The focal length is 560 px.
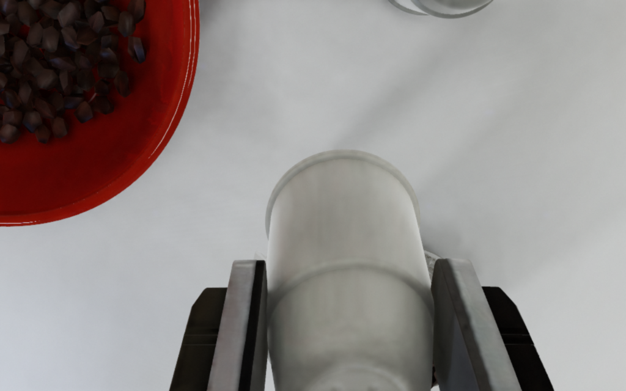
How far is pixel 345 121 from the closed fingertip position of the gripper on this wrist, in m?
0.14

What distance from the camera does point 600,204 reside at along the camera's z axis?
0.27 meters

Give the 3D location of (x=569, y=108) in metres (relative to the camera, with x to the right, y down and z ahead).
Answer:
(0.115, -0.039, 0.252)

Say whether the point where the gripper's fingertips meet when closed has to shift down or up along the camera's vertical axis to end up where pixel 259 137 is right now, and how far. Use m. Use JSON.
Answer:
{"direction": "up", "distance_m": 0.047}

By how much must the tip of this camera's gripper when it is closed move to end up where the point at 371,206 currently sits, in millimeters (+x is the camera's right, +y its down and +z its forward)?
(6, -18, 10)

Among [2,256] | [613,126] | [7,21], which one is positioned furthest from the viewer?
[2,256]

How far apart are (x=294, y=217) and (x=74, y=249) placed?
0.19m

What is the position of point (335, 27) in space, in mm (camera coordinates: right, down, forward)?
(10, -72, 239)

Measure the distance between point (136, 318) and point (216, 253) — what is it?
0.198 ft

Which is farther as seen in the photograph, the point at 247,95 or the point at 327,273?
the point at 247,95

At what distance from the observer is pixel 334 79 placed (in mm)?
248

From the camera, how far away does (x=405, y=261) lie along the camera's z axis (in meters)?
0.12

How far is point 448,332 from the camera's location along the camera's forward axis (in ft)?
0.34

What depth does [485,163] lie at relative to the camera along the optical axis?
263mm

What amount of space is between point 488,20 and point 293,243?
16.2 centimetres

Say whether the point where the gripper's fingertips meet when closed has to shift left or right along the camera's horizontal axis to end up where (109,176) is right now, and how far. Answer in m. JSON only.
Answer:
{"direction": "left", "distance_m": 0.084}

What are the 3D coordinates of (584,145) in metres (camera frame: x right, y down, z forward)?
(0.125, -0.023, 0.259)

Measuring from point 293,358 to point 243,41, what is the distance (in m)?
0.17

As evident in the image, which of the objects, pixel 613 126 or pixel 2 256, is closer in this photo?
pixel 613 126

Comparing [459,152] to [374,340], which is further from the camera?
[459,152]

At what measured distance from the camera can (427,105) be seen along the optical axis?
0.828 ft

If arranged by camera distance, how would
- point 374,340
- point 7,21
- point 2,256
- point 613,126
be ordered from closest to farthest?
point 374,340 → point 7,21 → point 613,126 → point 2,256

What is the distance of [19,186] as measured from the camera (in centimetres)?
22.5

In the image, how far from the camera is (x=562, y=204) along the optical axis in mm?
271

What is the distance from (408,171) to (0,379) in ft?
0.83

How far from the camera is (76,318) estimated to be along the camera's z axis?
0.30 metres

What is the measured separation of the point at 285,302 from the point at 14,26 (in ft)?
0.62
